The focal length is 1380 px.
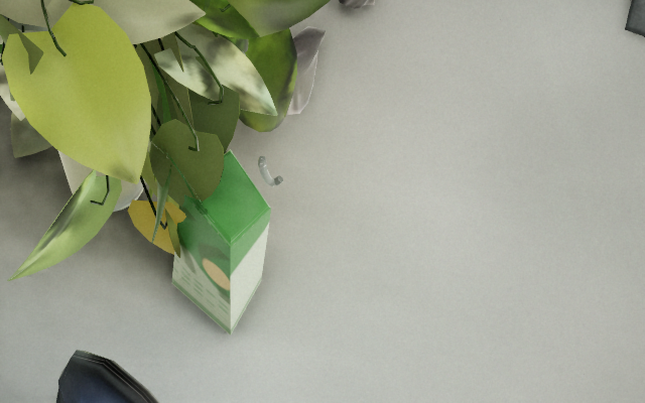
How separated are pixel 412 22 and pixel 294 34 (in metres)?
0.081

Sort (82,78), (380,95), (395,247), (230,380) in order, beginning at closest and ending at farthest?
1. (82,78)
2. (230,380)
3. (395,247)
4. (380,95)

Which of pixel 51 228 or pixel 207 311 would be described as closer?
pixel 51 228

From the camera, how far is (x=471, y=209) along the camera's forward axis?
2.799 ft

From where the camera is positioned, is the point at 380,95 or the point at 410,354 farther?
the point at 380,95

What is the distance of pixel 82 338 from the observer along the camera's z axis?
0.785 meters

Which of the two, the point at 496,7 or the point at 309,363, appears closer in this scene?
the point at 309,363

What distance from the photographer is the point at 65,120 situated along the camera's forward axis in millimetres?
659

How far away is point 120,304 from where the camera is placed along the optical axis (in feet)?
2.618

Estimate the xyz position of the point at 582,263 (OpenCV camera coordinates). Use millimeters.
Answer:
(159, 38, 841)

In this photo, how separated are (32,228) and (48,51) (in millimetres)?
188

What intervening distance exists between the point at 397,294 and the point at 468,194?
85 millimetres

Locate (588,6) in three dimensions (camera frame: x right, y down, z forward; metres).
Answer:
(0.182, -0.134, 0.944)

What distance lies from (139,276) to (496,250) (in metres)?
0.216

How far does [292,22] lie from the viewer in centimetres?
72.5

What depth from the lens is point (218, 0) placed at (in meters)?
0.708

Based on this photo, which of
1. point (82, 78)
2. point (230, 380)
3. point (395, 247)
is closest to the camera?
point (82, 78)

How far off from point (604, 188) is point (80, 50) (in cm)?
36.8

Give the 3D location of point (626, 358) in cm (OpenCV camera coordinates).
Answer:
(17.9, 9.2, 81.2)

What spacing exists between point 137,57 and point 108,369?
150 millimetres

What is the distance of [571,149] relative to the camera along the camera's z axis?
2.897ft

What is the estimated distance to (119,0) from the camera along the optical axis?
0.663 m

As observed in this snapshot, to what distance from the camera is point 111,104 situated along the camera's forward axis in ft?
2.183
